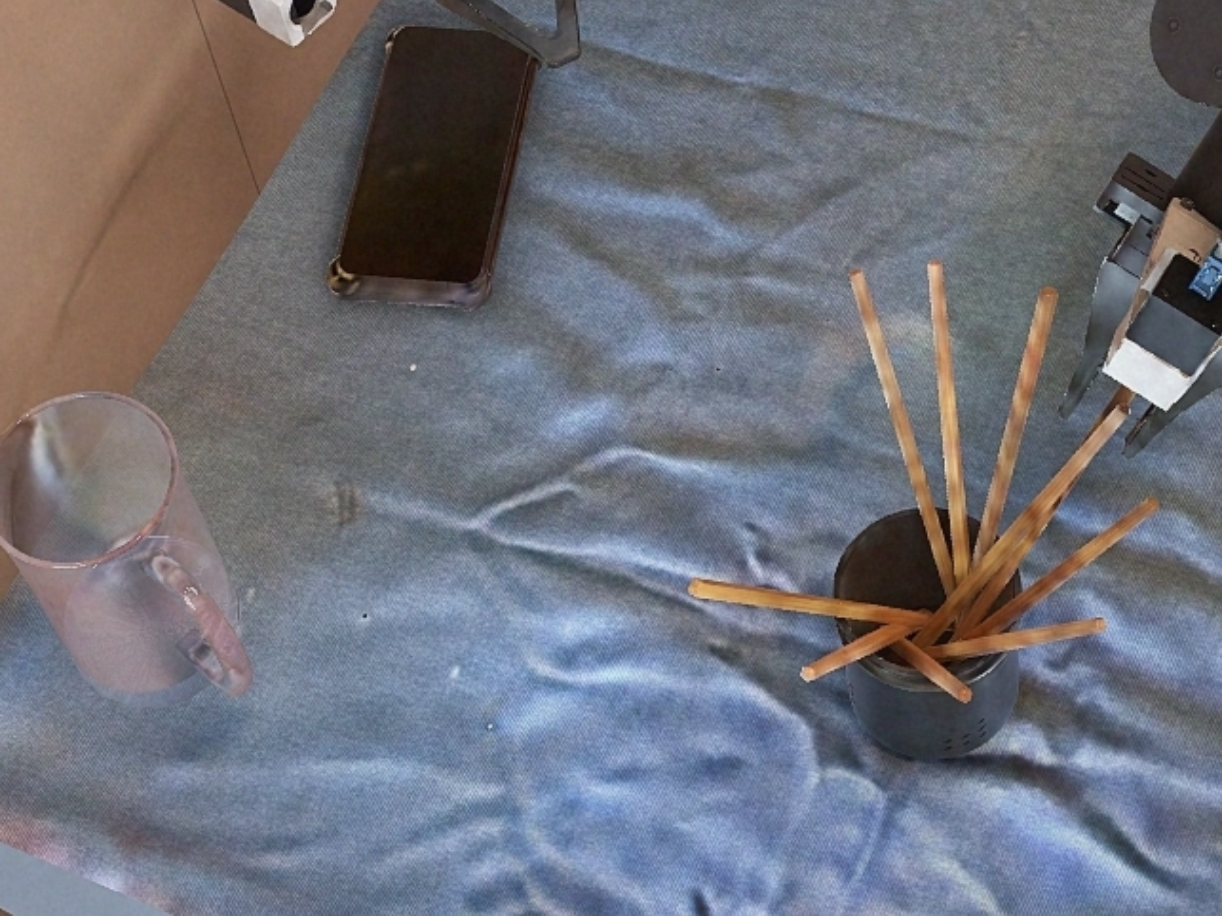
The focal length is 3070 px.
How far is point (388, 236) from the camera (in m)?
1.526
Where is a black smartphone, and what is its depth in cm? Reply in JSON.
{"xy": [472, 145], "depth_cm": 154.9}
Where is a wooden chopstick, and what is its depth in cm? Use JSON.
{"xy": [954, 601], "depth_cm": 132.1}
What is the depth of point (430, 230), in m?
1.525
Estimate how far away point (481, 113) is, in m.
1.559
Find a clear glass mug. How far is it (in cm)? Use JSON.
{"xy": [154, 629], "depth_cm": 135.7}
